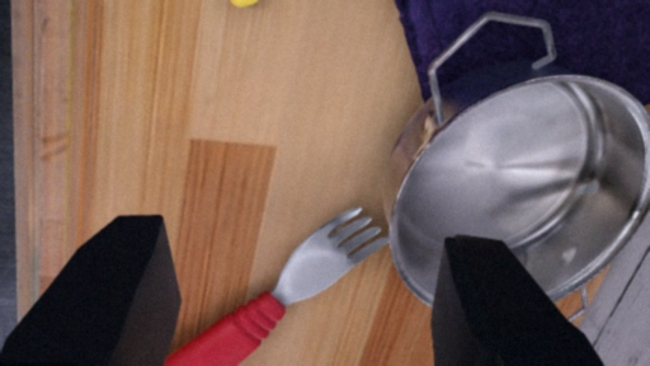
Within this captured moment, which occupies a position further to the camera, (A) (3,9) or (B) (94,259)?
(A) (3,9)

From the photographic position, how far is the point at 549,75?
20.6 centimetres

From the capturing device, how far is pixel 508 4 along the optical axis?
0.739 ft

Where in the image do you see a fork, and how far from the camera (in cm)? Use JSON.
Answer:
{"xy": [262, 317], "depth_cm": 26.6}

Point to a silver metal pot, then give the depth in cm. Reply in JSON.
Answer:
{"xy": [460, 153], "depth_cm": 25.1}

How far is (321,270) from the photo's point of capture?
272mm

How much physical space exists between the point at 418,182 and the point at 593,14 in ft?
0.29

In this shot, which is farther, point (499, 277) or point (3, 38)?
point (3, 38)

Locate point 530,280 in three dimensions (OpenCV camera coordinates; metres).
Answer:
(0.032, 0.015, 0.101)

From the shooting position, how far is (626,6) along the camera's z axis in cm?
23.6

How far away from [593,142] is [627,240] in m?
0.04

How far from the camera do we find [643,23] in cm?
24.1

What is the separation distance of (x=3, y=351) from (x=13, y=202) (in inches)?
30.91

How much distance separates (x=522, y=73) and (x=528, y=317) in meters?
0.14

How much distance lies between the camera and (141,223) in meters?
0.12

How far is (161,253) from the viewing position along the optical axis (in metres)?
0.12

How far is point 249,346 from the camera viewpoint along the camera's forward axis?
26.9 cm

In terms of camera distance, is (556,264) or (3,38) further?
(3,38)

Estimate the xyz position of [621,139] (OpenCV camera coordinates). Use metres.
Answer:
(0.112, -0.017, 0.248)
